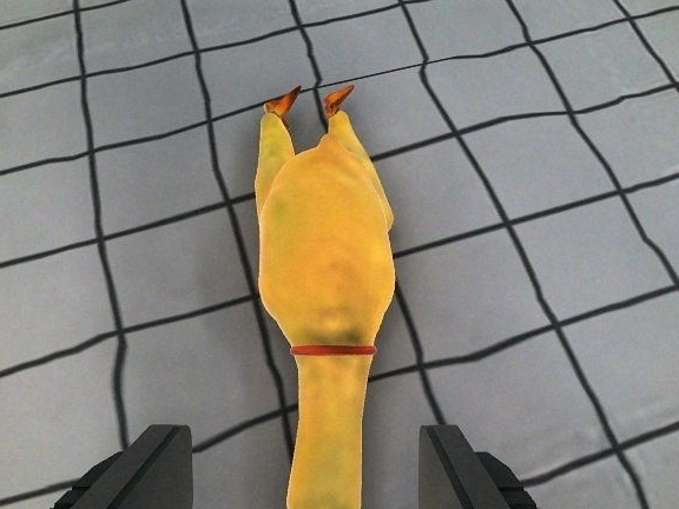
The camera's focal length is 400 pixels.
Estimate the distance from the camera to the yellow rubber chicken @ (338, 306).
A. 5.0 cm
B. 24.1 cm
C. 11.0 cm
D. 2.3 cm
C.
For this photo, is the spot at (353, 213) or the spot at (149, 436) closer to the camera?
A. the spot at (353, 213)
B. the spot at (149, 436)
B.
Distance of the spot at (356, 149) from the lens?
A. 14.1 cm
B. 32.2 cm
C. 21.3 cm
A.
